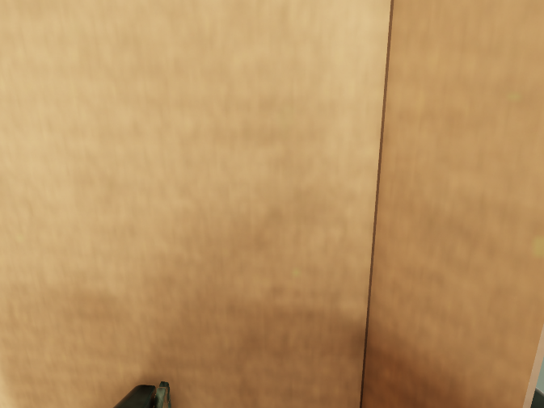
Q1. Is the point at (225,327) more in the foreground than the point at (439,242)? True or false?
A1. false

Q2. How distant is the point at (225,327) from the point at (112,343), in metres? Round it. Reply in plain English.
A2. Roughly 0.03 metres.

Q3. The point at (53,359) nearer to the lens than the point at (481,277)? True or false?
A3. false

Q4. Please give distance of the point at (242,174) from the point at (489,262). Give it in metres. Round it. Reply in plain English.
A4. About 0.04 metres, straight-line.

Q5. Please compute the straight-line distance between the point at (439,242) and the point at (53,359). Give it in metres. Round it. Reply in plain English.
A5. I'd say 0.09 metres.

